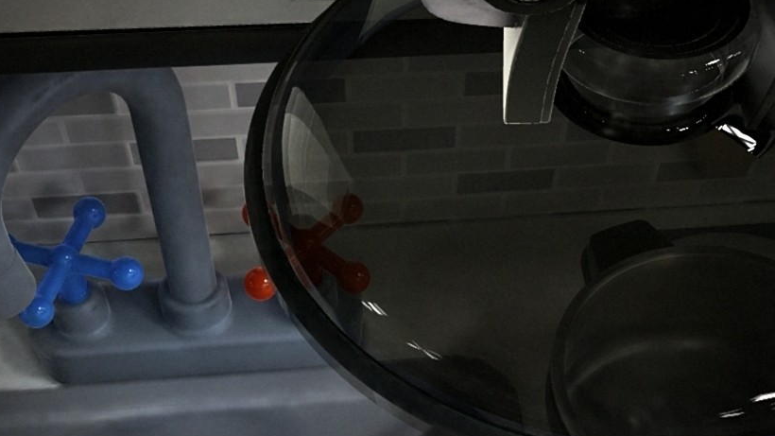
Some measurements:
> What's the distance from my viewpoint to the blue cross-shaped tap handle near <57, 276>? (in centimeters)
Around 41.3 centimeters.
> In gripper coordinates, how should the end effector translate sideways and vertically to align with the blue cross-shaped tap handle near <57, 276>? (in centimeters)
16.7 centimeters to the left; 3.0 centimeters up.
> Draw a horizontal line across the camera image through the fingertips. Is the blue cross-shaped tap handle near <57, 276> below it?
Yes.
